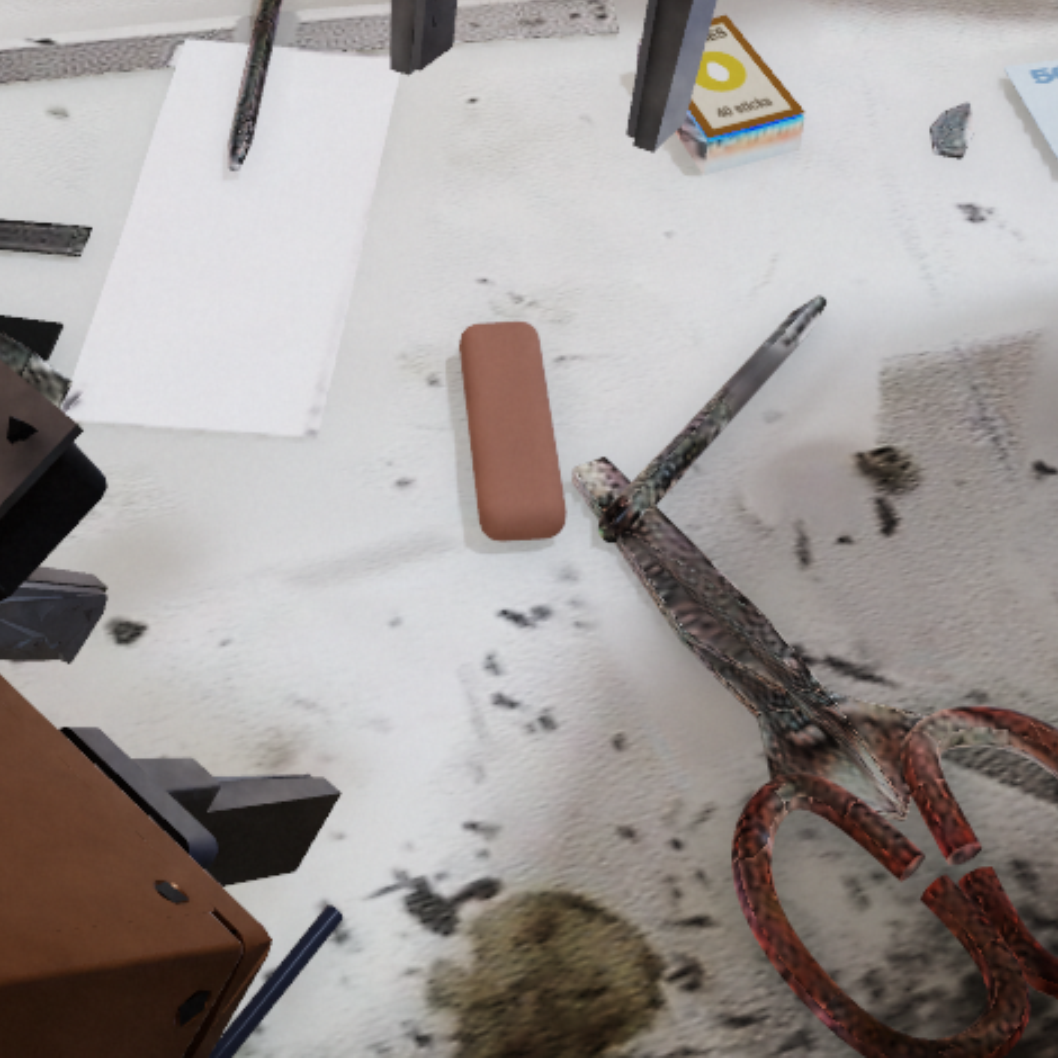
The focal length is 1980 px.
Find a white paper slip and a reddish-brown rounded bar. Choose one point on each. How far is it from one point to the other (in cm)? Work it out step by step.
White paper slip: at (226, 332), depth: about 60.3 cm
Reddish-brown rounded bar: at (523, 494), depth: about 53.7 cm
Difference across the image: about 9.8 cm
Depth difference = 60.3 - 53.7 = 6.6 cm
Total distance = sqrt(difference across the image^2 + depth difference^2) = sqrt(9.8^2 + 6.6^2) = 11.8 cm
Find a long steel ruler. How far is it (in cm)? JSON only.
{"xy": [86, 55], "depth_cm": 70.5}
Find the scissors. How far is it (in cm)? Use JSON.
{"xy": [811, 761], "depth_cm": 48.9}
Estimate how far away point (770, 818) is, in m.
0.471
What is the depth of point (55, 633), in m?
0.350
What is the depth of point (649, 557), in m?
0.532
